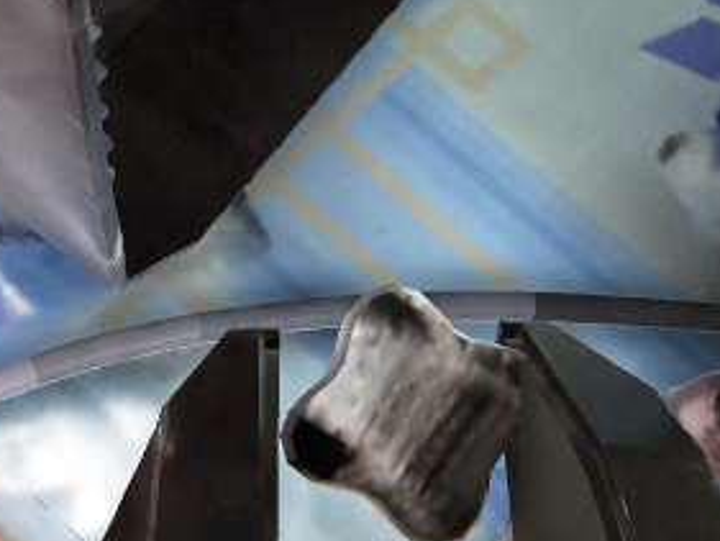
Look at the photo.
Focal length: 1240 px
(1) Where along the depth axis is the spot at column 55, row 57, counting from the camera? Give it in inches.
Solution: 5.8 in
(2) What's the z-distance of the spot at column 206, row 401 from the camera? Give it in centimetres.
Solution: 9.5 cm
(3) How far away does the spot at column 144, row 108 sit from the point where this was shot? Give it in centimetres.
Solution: 27.5 cm
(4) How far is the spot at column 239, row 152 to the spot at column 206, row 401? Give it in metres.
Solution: 0.184 m
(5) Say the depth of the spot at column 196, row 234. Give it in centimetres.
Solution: 26.7 cm
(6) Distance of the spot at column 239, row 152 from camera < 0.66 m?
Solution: yep
